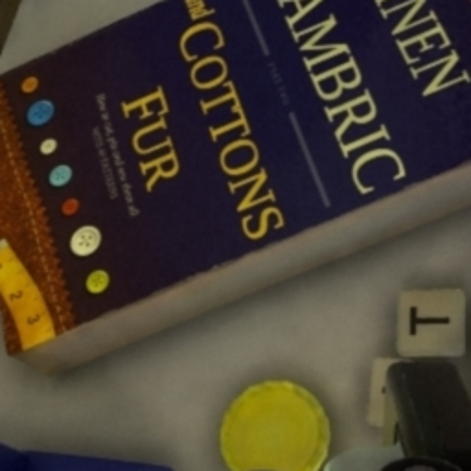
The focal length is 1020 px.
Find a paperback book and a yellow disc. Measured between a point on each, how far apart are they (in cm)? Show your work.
Paperback book: pixel (118, 203), depth ≈ 31.4 cm
Yellow disc: pixel (278, 444), depth ≈ 29.2 cm
Gap across the image ≈ 8.5 cm
Depth gap = 31.4 - 29.2 = 2.2 cm
Straight-line distance = √(gap across the image² + depth gap²) = √(8.5² + 2.2²) = 8.8 cm
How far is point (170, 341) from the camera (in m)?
0.321
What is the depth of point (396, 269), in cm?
31.0
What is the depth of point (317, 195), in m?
0.295
